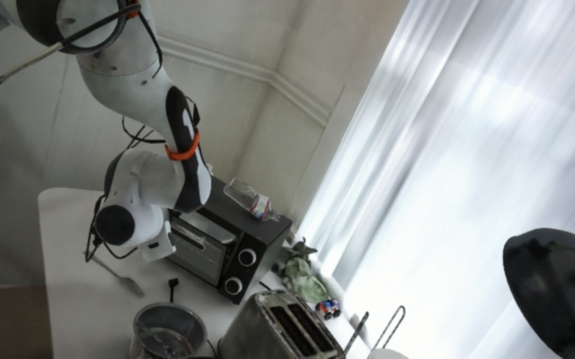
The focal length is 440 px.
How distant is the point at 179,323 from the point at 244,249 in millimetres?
239

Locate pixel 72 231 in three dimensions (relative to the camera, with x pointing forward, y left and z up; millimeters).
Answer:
(1171, 575, -138)

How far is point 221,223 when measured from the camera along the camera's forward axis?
44.74 inches

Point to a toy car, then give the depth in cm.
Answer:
(330, 304), 126.9 cm

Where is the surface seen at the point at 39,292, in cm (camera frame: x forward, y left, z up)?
(189.9, 107.3, -48.9)

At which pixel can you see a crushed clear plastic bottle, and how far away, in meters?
(255, 207), 1.194 meters

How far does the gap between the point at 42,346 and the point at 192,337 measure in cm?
105.9

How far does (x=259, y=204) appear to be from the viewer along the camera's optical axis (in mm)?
1203

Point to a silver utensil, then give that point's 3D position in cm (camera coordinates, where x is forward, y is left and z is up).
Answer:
(126, 282), at (106.5, 39.2, -25.0)

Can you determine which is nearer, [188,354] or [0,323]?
[188,354]

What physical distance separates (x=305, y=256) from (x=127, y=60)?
98.6 centimetres

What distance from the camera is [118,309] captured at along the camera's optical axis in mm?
996

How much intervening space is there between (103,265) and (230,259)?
31.6 cm

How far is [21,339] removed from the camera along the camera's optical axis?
1667 mm

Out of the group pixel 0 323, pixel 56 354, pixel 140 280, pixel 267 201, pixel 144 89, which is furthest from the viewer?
pixel 0 323

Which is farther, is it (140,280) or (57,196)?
(57,196)

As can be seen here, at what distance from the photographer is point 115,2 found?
45.8cm

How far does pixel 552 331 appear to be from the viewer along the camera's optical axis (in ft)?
1.971

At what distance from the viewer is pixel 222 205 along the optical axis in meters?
1.196

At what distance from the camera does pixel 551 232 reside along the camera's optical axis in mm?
671
